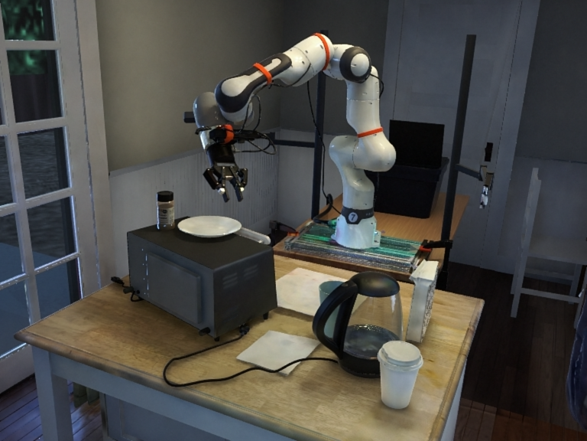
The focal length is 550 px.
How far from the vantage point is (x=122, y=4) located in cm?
283.7

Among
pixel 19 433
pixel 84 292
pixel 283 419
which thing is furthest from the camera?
pixel 84 292

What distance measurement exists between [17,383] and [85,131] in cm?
125.7

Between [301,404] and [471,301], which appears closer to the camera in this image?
[301,404]

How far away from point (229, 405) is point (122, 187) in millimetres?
2170

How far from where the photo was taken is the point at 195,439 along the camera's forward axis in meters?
1.57

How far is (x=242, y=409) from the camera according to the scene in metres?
1.12

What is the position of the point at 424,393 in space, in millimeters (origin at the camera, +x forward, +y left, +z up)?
(1193, -285, -374)

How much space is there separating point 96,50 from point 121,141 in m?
0.50

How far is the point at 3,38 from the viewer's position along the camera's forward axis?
2.27m

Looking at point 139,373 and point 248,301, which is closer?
point 139,373

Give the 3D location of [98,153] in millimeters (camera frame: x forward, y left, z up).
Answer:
(2832, 1003, 345)

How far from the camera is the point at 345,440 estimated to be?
1043 millimetres

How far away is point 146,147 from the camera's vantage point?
3.19 metres

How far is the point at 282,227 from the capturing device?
212.4cm

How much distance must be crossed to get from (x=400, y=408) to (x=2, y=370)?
2.11 meters

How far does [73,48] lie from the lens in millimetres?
2594
